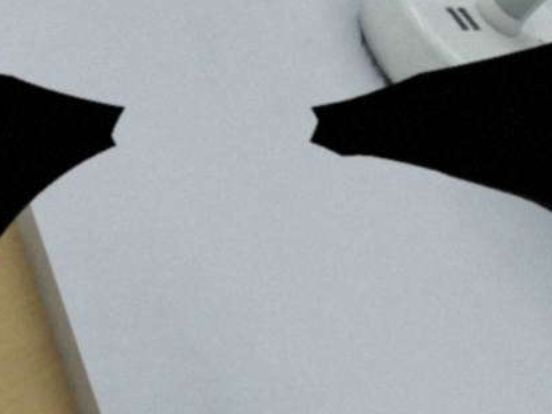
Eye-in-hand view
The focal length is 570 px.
[INFO] the point at (214, 155) distance from viewpoint (metres): 0.199
[INFO] the point at (72, 7) distance from viewpoint (metres): 0.210
[INFO] the point at (512, 171) distance from viewpoint (metres): 0.018
[INFO] the point at (262, 350) distance from viewpoint (metres): 0.160
[INFO] the point at (423, 193) distance from viewpoint (metres): 0.240
[INFO] the point at (4, 304) distance from viewpoint (metres): 0.154
[INFO] est. distance the point at (262, 350) to the point at (72, 7) (metres): 0.137
[INFO] depth to the point at (181, 152) (metres): 0.193
